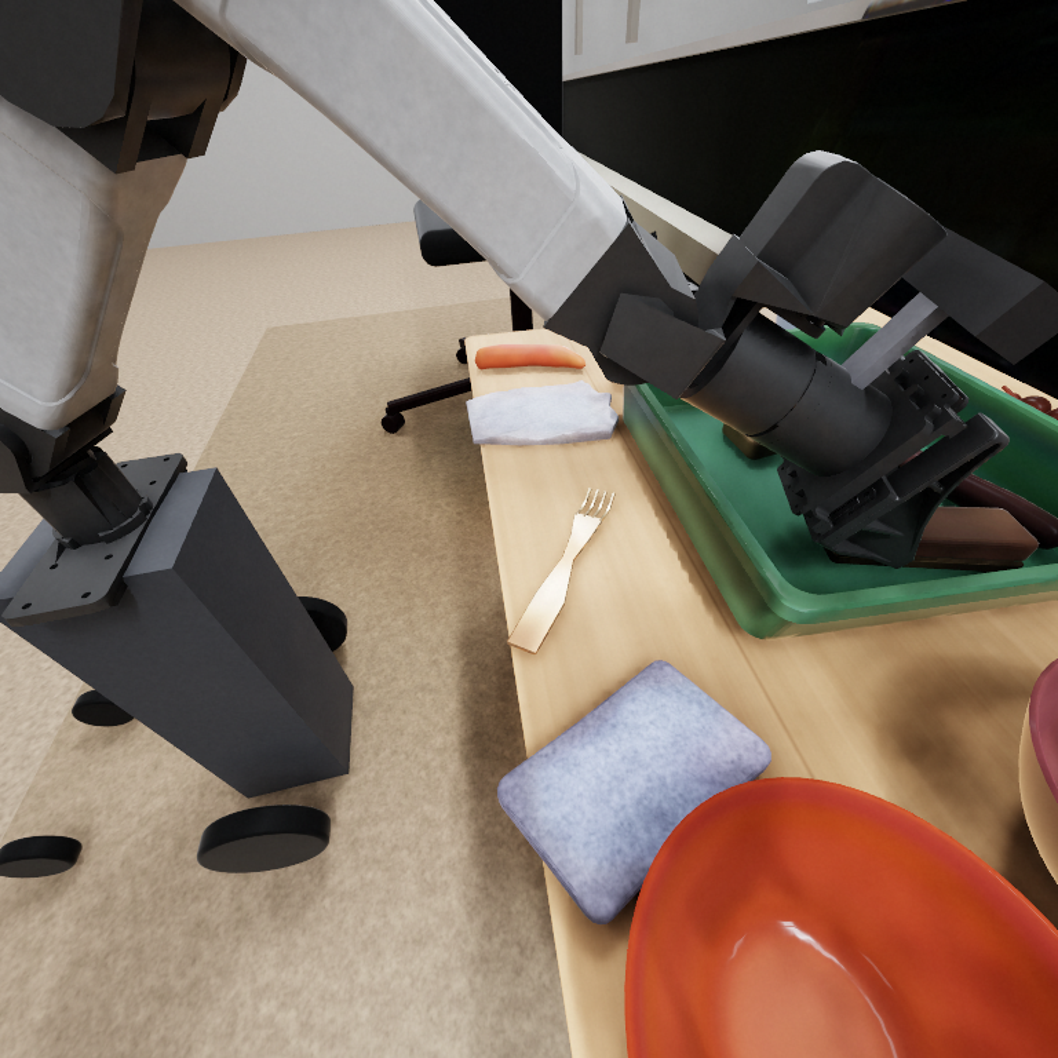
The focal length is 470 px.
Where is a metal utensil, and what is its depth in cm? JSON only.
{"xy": [586, 526], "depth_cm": 37.3}
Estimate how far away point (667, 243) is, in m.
1.500
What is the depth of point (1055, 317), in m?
0.192
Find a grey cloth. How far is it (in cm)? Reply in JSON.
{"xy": [531, 426], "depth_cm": 48.1}
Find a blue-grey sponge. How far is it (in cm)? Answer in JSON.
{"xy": [626, 763], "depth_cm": 23.2}
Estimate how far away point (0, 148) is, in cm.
20.5
